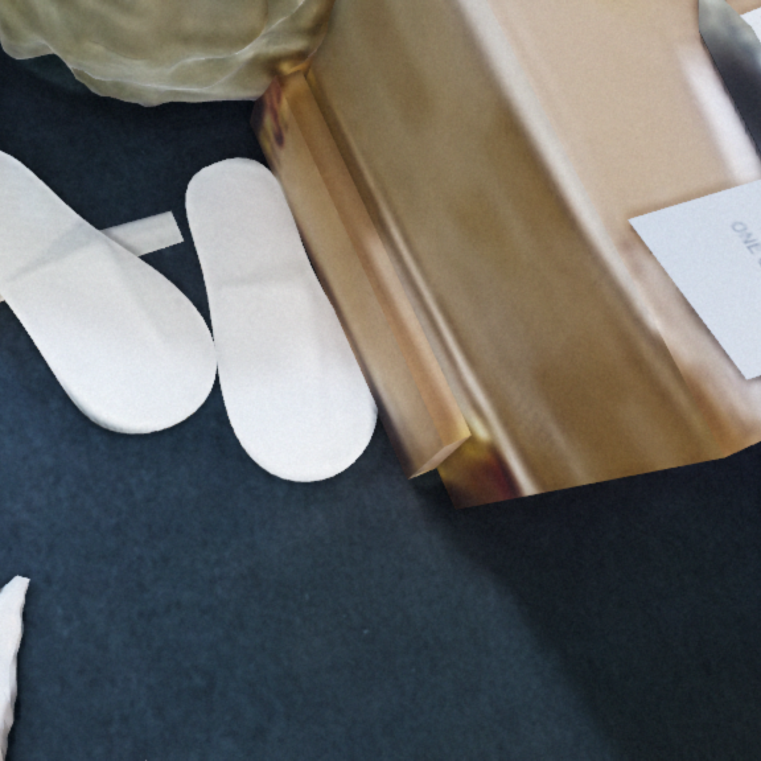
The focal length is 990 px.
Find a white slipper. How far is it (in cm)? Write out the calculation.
Position in the image: (45, 274)
Edge pixels: (23, 325), (125, 249)
Size in the image = √((125 − 23)² + (325 − 249)²) = 127 px
Real size ≈ 10.1 cm
Distance from the camera = focal length × real size / size in the image = 990 × 10.1 / 127 = 78.7 cm
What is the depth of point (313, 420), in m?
0.758
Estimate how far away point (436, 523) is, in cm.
74.7
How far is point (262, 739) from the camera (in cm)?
67.4
